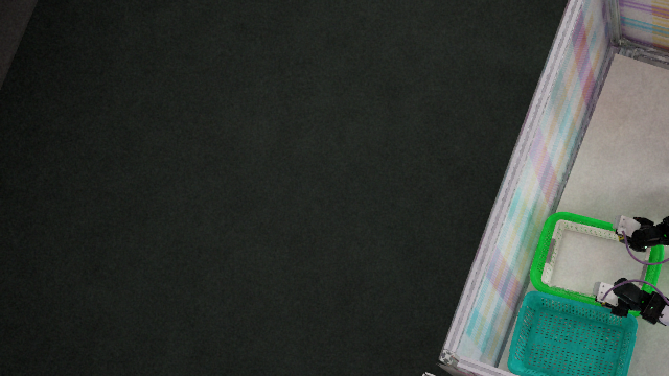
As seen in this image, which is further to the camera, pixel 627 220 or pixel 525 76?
pixel 525 76

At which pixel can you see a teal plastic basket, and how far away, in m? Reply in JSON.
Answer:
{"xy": [530, 302], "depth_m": 4.434}

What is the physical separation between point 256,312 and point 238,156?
62.8 centimetres

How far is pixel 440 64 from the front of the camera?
18.213 ft

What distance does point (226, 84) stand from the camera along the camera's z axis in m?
5.73

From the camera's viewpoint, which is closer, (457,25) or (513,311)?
(513,311)

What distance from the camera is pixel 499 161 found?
541.5 cm

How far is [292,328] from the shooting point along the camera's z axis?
5.45m

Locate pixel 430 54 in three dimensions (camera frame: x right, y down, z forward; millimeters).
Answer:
(371, -516, 5569)

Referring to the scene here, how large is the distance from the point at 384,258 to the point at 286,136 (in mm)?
630

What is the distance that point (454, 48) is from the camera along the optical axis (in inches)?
218.64

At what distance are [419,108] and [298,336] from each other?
0.99 meters

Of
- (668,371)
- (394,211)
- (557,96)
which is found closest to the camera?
(557,96)

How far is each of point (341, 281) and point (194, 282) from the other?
1.906 feet

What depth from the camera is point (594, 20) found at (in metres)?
4.24

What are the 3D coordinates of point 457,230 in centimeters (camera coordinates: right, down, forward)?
(46.1, 15.9, 539.2)

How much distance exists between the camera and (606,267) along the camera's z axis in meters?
4.43

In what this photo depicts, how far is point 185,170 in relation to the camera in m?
5.68
